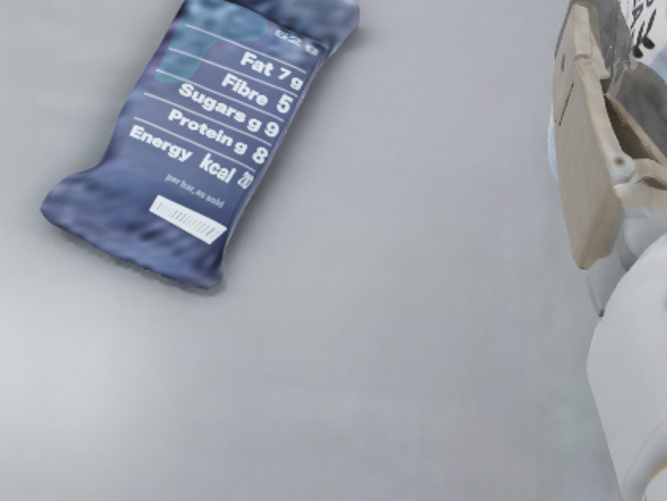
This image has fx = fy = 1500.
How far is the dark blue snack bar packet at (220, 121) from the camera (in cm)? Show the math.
Physical size: about 5.8 cm
Endpoints: (137, 77), (275, 151)
Apparent size = sqrt((275 - 137)^2 + (151 - 77)^2) = 157 px
Distance from the camera = focal length * physical size / apparent size = 1500 * 5.8 / 157 = 55.4 cm
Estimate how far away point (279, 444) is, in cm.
52.8
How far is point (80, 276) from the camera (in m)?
0.550
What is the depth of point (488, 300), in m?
0.546
